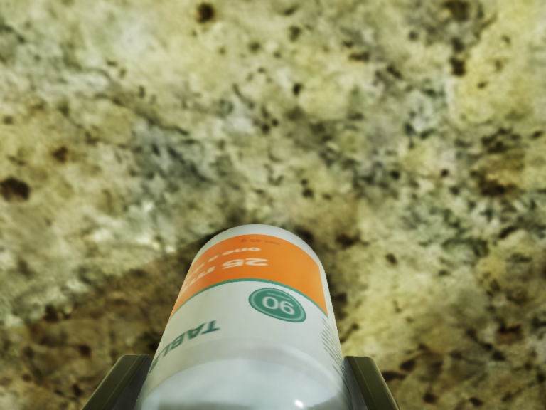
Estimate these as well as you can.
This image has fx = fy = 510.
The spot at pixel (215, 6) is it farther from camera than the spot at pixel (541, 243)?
nope
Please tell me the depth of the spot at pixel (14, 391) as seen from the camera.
about 196 mm
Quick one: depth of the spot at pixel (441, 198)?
about 174 mm
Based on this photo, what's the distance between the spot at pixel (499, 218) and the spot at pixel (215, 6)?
about 118 mm
